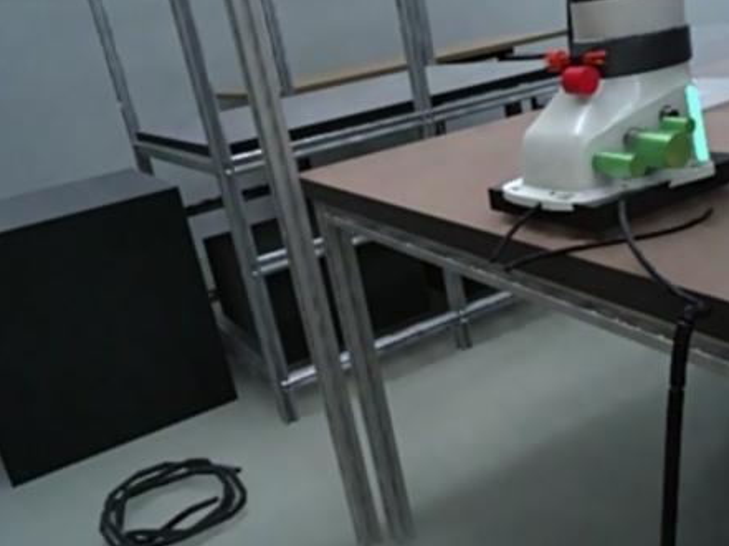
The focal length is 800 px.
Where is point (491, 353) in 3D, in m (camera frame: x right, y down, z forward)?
(0.361, 0.227, 2.248)

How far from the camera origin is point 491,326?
2.427 m

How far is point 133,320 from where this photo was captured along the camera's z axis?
7.031 ft

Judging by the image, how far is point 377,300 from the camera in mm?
2243

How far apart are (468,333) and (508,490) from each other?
734 mm

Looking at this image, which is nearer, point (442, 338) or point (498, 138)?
point (498, 138)

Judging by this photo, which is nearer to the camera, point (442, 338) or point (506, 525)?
point (506, 525)

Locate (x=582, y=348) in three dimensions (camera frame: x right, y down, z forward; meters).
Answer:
(0.598, 0.206, 2.155)

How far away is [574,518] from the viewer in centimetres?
147.9

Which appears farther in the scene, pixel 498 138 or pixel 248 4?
pixel 498 138

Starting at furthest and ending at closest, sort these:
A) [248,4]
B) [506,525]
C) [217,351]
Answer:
1. [217,351]
2. [506,525]
3. [248,4]

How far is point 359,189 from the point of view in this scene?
1.151 meters

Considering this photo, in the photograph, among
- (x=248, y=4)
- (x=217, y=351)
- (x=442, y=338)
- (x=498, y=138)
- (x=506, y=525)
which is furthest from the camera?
(x=442, y=338)

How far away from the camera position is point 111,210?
2.070 m

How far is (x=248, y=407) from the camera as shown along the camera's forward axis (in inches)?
88.42

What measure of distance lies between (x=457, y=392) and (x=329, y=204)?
0.963 m

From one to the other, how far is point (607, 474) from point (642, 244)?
1.026m

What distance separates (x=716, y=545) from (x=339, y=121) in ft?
4.267

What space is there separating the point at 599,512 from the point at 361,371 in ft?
1.750

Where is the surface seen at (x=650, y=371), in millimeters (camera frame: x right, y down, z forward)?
(715, 246, 1950)

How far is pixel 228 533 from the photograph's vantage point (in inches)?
66.60

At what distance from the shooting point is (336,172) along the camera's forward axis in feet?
4.301

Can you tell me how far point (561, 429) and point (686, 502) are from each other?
1.246 feet
